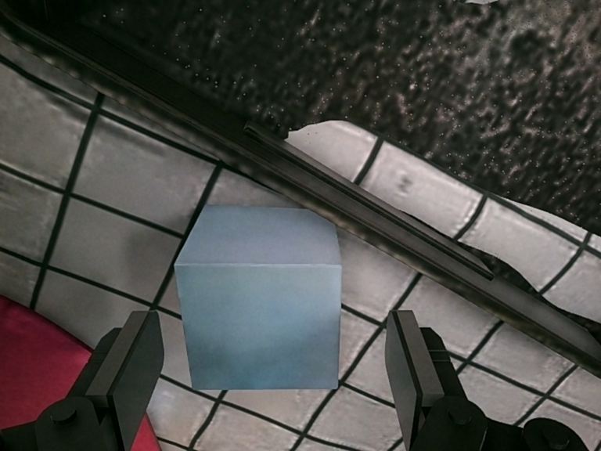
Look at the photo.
Could you estimate how far the surface at (108, 377) is from the camera? Use a full sentence.
Measured from the camera, the surface at (108, 377) is 11.7 cm away.

What distance separates the light blue cube located at (247, 333) from the camera? Use a full sentence.
In this image, the depth of the light blue cube located at (247, 333) is roughly 15.3 cm.

distance camera the surface at (498, 124)
Use a full sentence.
The surface at (498, 124) appears at a camera distance of 17.2 cm.

Please report the distance between the lens and the surface at (273, 371). Use a full sentence.
From where the picture was taken, the surface at (273, 371) is about 16.1 cm away.

Of the two, the surface at (137, 411) and the surface at (282, 118), which is closest to the camera? Use a full sentence.
When the surface at (137, 411) and the surface at (282, 118) are compared by distance to the camera, the closer is the surface at (137, 411).

Let me know the depth of the surface at (355, 207). Use a full sentence.
The scene depth at the surface at (355, 207) is 15.9 cm.

How far away from the viewer does the surface at (268, 139) sit? Use a full sentence.
Relative to the camera, the surface at (268, 139) sits at a depth of 15.7 cm.

What is the direct line distance between the surface at (273, 371) and the light blue cube located at (247, 333)? Use a full sentence.
The vector from the surface at (273, 371) to the light blue cube located at (247, 333) has a length of 1.8 cm.

